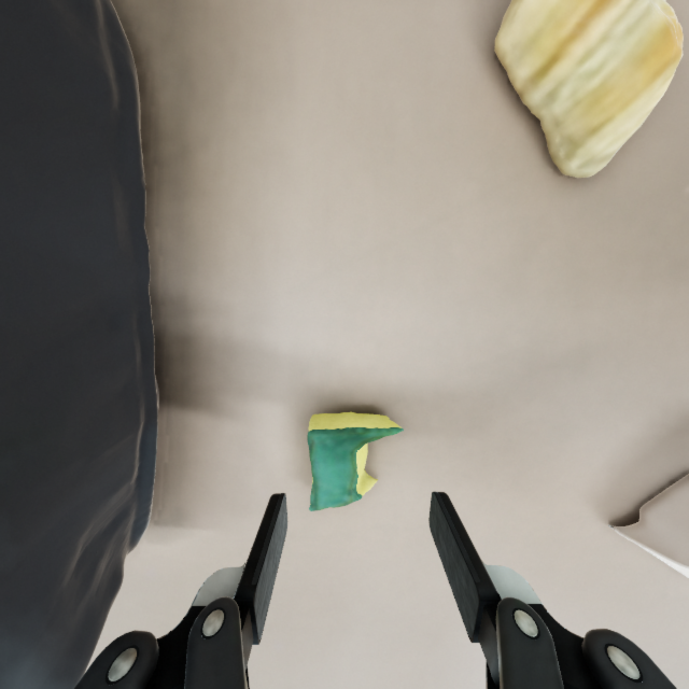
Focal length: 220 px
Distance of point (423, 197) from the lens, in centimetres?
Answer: 12.9 cm.
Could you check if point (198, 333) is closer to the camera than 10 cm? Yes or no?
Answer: No.
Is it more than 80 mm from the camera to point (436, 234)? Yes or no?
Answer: Yes.
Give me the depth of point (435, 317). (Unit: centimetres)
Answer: 14.5 cm.
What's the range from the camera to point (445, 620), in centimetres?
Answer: 21.0 cm.
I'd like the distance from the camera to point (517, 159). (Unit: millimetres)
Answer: 126 mm.
